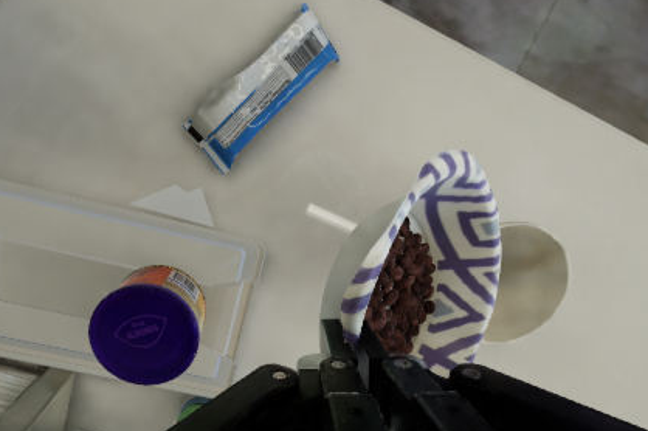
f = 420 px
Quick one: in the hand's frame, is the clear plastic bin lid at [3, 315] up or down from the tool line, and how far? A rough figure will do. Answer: Down 7 centimeters
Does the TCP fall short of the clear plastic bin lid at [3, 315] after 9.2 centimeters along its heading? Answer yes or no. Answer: Yes
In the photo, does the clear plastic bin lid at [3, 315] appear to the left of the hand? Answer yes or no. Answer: Yes
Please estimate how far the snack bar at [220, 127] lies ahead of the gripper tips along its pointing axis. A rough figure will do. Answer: 20 centimeters
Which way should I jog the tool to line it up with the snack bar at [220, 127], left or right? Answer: Left
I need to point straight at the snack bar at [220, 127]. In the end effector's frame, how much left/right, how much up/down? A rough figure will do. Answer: Left 6 centimeters, up 9 centimeters
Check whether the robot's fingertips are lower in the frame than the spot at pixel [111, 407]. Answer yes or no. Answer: No
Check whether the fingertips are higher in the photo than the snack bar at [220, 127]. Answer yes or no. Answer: No
